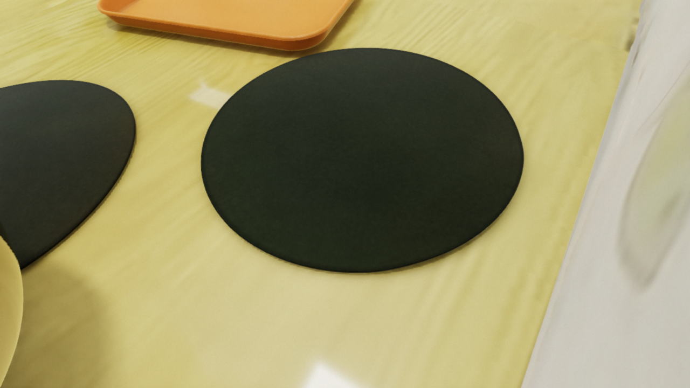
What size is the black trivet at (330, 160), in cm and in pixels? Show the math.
True size ≈ 17.4 cm
Endpoints: (200, 160), (523, 160)
Size in the image = 523 − 200 = 323 px
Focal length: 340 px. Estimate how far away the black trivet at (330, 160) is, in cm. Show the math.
Distance = focal length × true size / size in the image = 340 × 17.4 / 323 = 18.3 cm
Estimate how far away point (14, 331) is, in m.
0.10
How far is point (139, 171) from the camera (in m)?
0.19
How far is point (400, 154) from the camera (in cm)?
18.5
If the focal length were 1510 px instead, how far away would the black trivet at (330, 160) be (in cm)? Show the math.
Distance = focal length × true size / size in the image = 1510 × 17.4 / 323 = 81.3 cm
